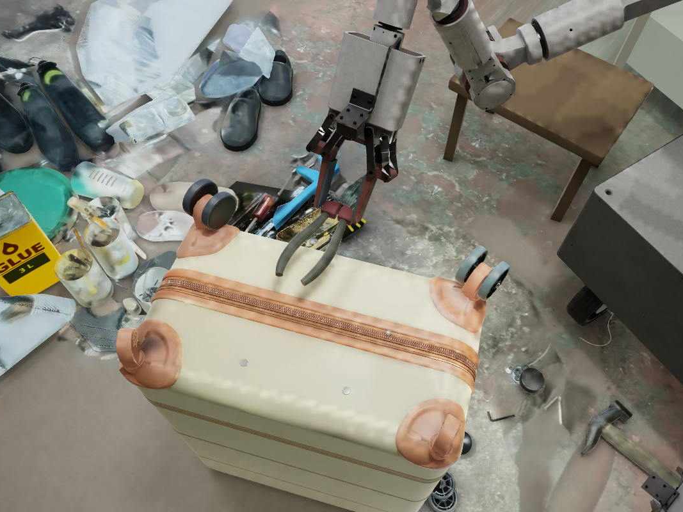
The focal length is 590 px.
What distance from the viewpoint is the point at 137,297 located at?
1.221m

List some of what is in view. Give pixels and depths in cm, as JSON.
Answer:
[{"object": "pale plastic scrap", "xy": [257, 52], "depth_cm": 153.7}, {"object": "black shoe", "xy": [278, 84], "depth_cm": 154.9}]

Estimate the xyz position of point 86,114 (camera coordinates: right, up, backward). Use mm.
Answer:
(-635, 354, -1494)

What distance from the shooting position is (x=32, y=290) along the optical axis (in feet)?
4.118

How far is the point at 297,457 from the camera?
776 mm

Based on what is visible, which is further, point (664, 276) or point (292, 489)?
point (292, 489)

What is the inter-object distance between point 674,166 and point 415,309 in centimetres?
58.0

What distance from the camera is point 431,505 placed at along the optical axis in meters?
1.039

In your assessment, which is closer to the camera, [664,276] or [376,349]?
[376,349]

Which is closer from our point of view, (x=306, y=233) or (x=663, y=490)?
(x=306, y=233)

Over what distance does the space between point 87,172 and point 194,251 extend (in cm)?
75.2

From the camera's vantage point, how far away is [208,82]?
1487mm

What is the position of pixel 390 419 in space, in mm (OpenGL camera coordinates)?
(52, -173, -623)

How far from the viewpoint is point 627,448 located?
3.520 feet

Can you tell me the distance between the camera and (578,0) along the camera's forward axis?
84.1 cm

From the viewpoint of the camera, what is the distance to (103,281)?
1223 mm

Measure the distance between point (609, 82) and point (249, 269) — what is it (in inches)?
37.50

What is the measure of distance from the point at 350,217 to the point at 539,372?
0.657m
